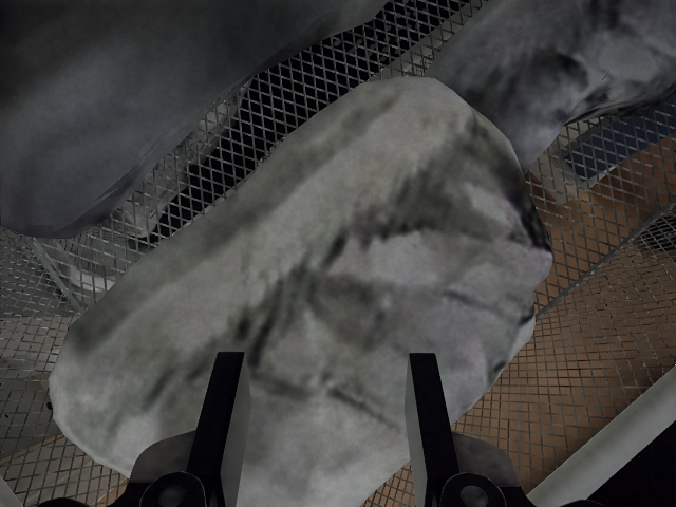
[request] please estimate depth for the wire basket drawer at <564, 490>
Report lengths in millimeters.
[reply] Approx. 178mm
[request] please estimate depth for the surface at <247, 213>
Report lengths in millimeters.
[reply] Approx. 220mm
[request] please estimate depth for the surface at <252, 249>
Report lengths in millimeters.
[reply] Approx. 216mm
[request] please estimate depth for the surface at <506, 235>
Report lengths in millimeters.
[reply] Approx. 221mm
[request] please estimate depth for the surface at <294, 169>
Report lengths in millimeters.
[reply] Approx. 220mm
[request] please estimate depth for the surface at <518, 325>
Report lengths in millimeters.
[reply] Approx. 219mm
